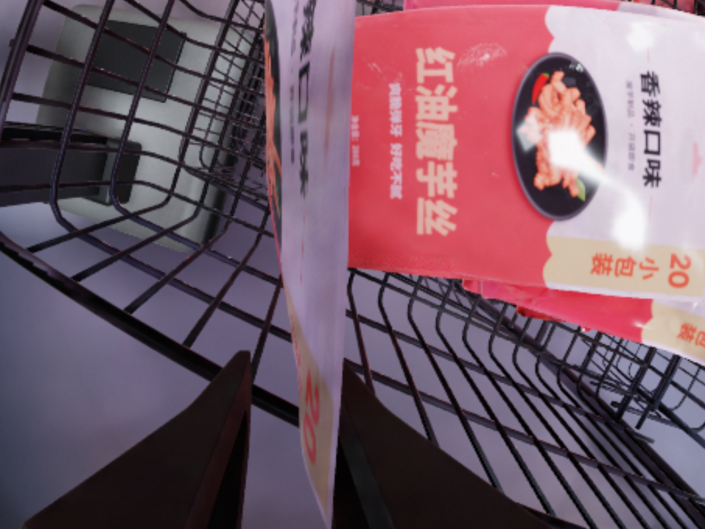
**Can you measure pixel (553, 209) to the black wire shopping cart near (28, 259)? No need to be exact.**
~28 centimetres

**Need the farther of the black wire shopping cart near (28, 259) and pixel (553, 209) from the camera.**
Farther: pixel (553, 209)

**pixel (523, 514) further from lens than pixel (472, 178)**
No

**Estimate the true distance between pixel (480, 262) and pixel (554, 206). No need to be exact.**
I get 6 centimetres.

